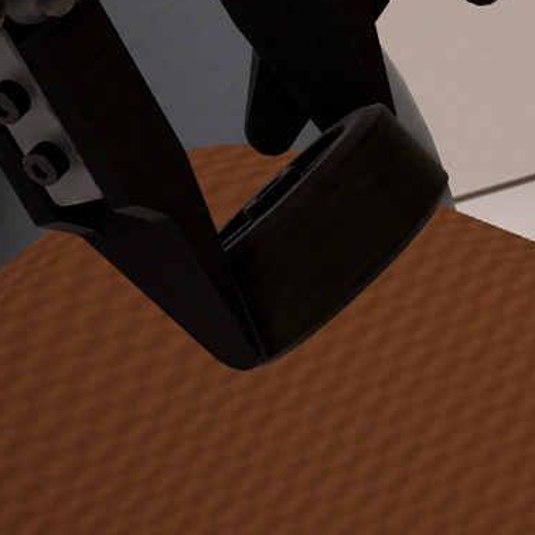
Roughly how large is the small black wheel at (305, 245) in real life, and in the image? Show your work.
Actual size ≈ 3.4 cm
Edge pixels: (245, 302), (417, 141)
Size in the image = √((417 - 245)² + (302 - 141)²) = 236 px
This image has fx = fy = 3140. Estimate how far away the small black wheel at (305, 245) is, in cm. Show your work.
Distance from the camera = focal length × actual size / size in the image = 3140 × 3.4 / 236 = 45.2 cm
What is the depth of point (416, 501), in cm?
65.8
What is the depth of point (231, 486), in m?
0.665
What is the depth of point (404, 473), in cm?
66.6
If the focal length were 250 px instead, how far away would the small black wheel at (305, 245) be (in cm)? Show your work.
Distance from the camera = focal length × actual size / size in the image = 250 × 3.4 / 236 = 3.6 cm
